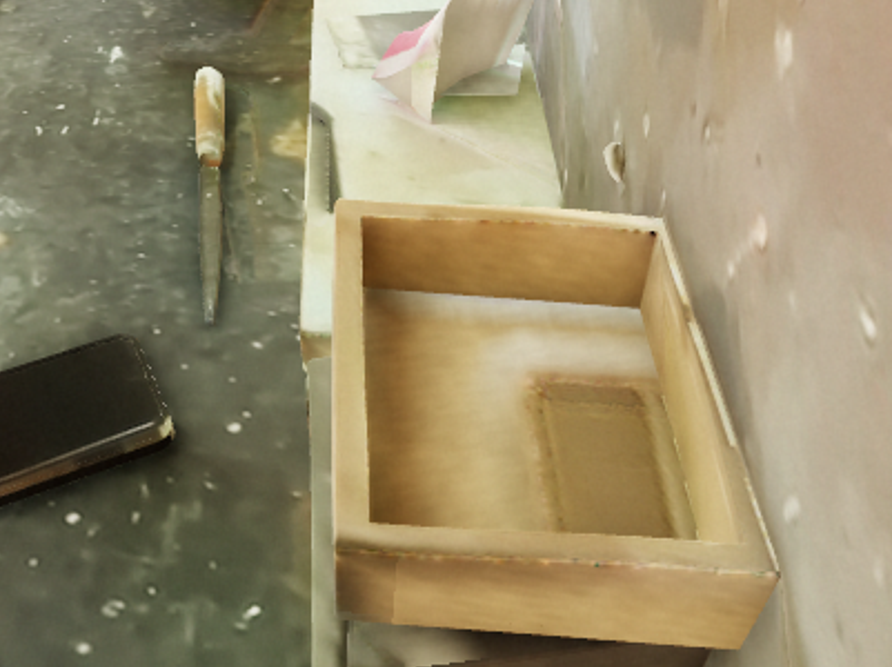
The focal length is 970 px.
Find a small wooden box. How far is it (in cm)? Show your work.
Pixel: (612, 452)
Opposite edges: (546, 635), (565, 209)
Size in the image = √((565 - 546)² + (635 - 209)²) = 426 px
Actual size ≈ 12.8 cm
Distance = focal length × actual size / size in the image = 970 × 12.8 / 426 = 29.1 cm
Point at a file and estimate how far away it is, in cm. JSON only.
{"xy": [210, 152], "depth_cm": 62.2}
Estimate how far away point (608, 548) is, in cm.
22.6
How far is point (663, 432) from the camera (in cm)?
29.4
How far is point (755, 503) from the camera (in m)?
0.241
